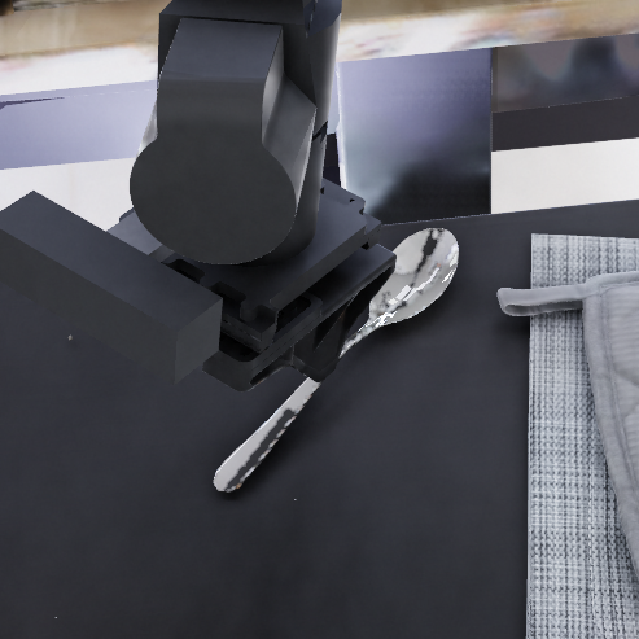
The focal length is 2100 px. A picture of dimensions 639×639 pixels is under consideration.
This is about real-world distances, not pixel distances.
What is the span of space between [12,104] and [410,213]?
253 mm

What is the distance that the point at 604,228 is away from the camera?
102.7cm

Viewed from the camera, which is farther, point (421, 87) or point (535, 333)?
point (421, 87)

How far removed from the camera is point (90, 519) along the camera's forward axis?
36.37 inches

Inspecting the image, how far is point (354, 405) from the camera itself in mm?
960

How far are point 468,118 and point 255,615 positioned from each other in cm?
43.4

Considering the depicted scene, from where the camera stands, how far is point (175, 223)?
714mm

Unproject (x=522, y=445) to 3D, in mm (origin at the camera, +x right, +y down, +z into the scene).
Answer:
(91, 56, 943)

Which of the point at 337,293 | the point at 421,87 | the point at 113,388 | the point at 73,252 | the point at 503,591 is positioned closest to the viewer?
the point at 73,252

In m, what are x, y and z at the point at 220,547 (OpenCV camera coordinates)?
(-0.043, 0.099, 0.912)

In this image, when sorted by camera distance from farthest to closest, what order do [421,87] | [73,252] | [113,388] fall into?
[421,87] → [113,388] → [73,252]

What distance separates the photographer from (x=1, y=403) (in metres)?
0.968

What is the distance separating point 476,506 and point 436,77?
35.7cm

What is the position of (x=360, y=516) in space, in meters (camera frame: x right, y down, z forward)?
(0.018, 0.086, 0.920)

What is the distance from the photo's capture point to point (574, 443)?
93.9cm

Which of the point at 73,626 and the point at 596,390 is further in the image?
the point at 596,390

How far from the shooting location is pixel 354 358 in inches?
38.52

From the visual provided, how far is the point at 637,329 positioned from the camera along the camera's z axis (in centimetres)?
96.7

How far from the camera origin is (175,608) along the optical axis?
0.892 m

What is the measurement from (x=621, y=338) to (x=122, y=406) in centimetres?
23.1

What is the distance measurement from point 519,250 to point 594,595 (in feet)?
0.657

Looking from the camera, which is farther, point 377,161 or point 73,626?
point 377,161

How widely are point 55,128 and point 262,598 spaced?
412 millimetres
